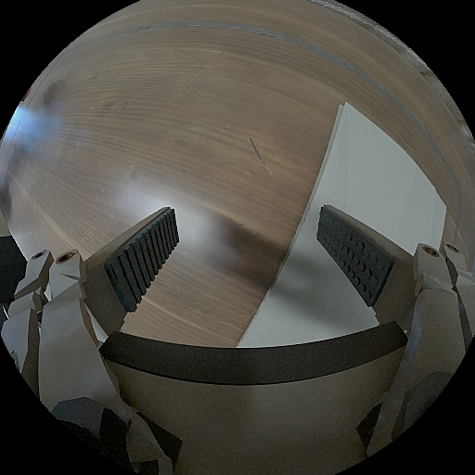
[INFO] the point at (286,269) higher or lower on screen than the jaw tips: lower
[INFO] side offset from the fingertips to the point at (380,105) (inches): right by 7
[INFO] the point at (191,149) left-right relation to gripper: left
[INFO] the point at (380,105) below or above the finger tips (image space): above
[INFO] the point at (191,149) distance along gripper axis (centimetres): 6
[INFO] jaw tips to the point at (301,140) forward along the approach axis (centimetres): 6
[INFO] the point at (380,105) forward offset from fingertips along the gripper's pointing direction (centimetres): 9
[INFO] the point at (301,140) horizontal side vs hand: right
